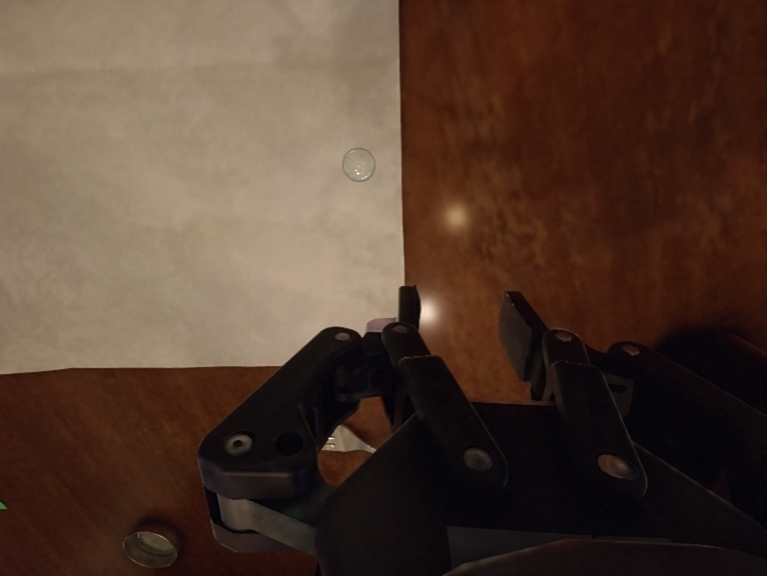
> Which of the clear round pebble located at column 353, row 164 and the small round container located at column 158, row 539 has the smaller distance to the fingertips?
The clear round pebble.
> In this wrist-cam shot, is the surface at column 412, row 99 on the left or the right side of the fingers?
Left.
> The surface at column 40, row 476: nearer than 700 millimetres to the end effector's fingertips? Reply YES or NO.
YES.
> For a straight-on approach to the surface at column 549, row 44, what lateral and vertical repositioning does the gripper need first?
47 millimetres to the right; 111 millimetres up.
> Tell me whether the surface at column 412, row 99 is above or below the gripper axis in the wrist view, and how far.
87 millimetres up.
> Find the depth of the surface at column 412, row 99.
200 millimetres.
